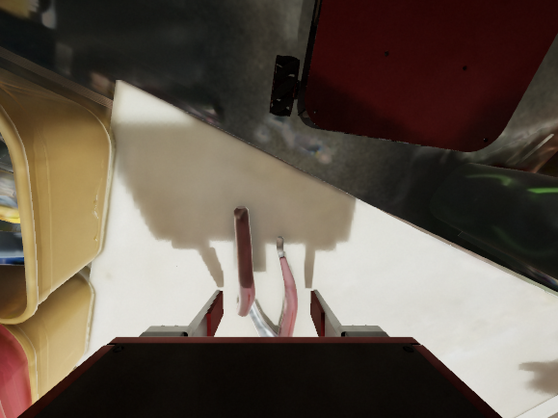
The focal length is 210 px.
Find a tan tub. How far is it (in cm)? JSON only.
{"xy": [69, 156], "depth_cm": 12.8}
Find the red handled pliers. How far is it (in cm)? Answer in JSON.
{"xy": [240, 217], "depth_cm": 17.0}
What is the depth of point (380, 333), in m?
0.12
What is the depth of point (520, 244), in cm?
63.3
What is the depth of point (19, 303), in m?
0.16
